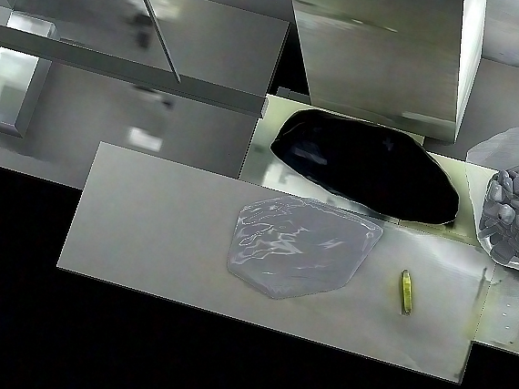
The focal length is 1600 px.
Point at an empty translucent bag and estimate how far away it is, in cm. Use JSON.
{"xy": [317, 232], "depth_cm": 448.2}
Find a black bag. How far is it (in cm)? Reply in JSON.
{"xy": [416, 191], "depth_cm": 446.5}
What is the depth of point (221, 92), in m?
3.520
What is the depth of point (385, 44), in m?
4.012
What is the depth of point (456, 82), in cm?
411.8
